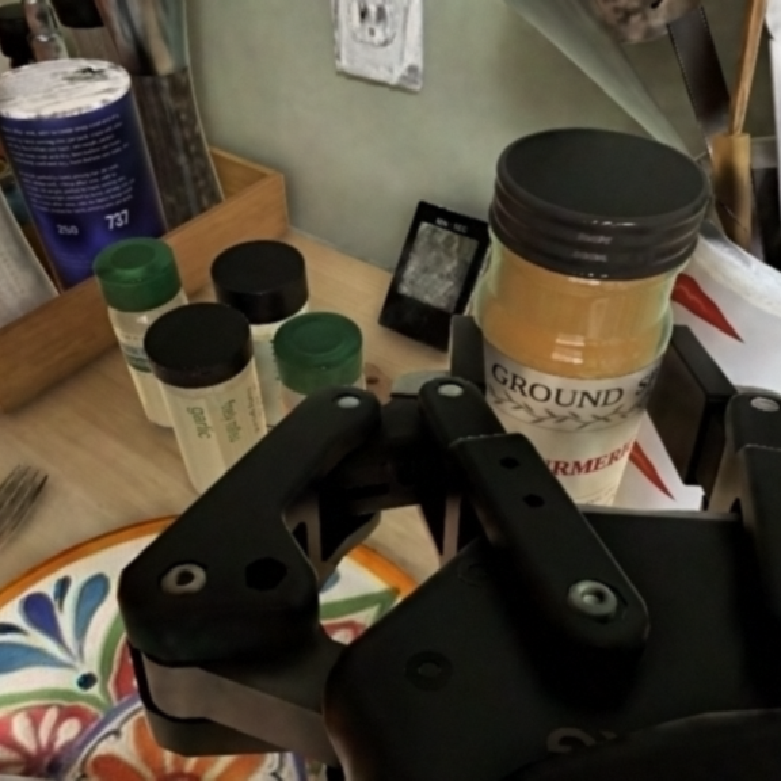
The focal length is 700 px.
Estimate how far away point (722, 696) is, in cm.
7.4
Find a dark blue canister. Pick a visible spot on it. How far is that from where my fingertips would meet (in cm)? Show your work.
Where the fingertips would meet: pixel (561, 353), depth ≈ 17.3 cm
Dark blue canister: pixel (80, 170), depth ≈ 42.4 cm
Ahead = object depth - fingertip depth = 42.4 - 17.3 = 25.1 cm
Right of the fingertips ≈ -23.4 cm
Down from the fingertips ≈ -12.4 cm
Straight-line distance = √(ahead² + right² + down²) = √(25.1² + (-23.4)² + (-12.4)²) = 36.5 cm
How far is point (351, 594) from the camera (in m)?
0.331
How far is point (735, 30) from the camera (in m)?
0.326
